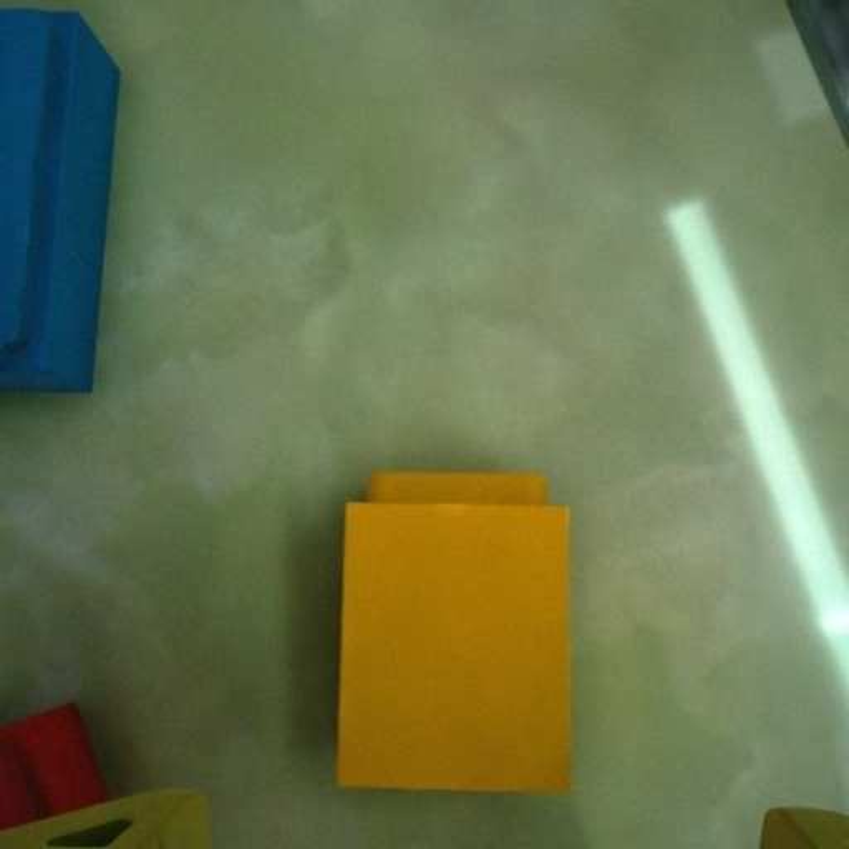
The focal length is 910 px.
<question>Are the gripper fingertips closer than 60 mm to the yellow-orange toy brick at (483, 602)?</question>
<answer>yes</answer>
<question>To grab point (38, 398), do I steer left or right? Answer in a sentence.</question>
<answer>In the photo, point (38, 398) is found to the left of the gripper.</answer>
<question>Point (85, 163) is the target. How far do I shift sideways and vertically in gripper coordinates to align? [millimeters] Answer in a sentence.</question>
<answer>In the gripper frame, pointing the fingers straight at point (85, 163) calls for a shift of 71 mm left and 57 mm up.</answer>
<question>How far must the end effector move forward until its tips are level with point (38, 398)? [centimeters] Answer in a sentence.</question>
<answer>To be level with point (38, 398), the gripper must still advance 8.4 cm.</answer>
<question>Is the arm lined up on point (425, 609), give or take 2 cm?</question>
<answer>yes</answer>
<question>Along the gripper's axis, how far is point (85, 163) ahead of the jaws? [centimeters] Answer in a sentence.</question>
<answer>Measured along the approach axis, the fingertips are short of point (85, 163) by 9.3 cm.</answer>
